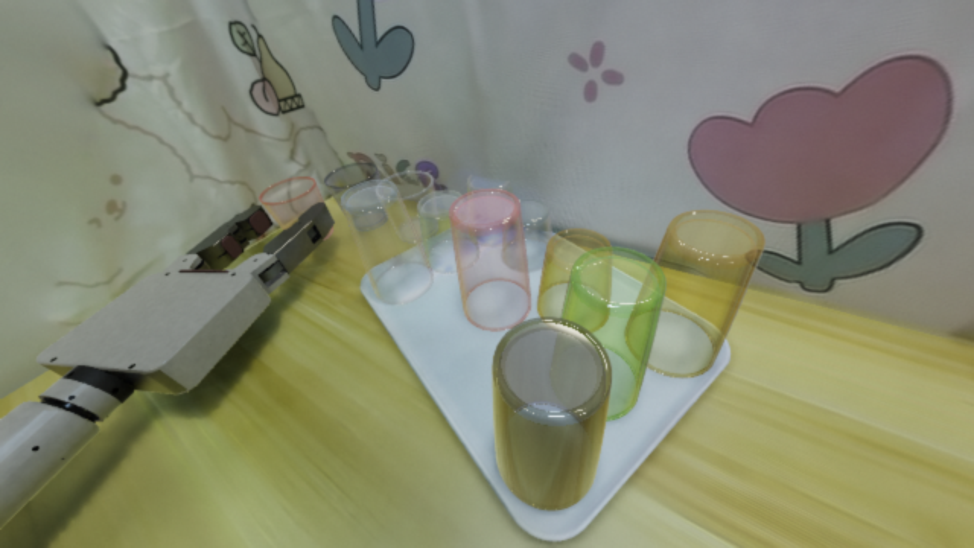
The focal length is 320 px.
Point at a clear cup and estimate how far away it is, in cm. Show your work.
Pixel: (405, 267)
Opposite edges: (363, 182), (411, 301)
Size in pixels = √((411 − 363)² + (301 − 182)²) = 128 px
True size ≈ 14.9 cm
Distance = focal length × true size / size in pixels = 320 × 14.9 / 128 = 37.2 cm
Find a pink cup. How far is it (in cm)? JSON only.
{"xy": [492, 248], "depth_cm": 28.9}
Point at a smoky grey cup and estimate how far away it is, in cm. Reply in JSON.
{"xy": [551, 407], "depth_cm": 15.8}
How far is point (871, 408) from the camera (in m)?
0.270
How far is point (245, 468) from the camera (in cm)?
28.9
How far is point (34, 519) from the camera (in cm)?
27.7
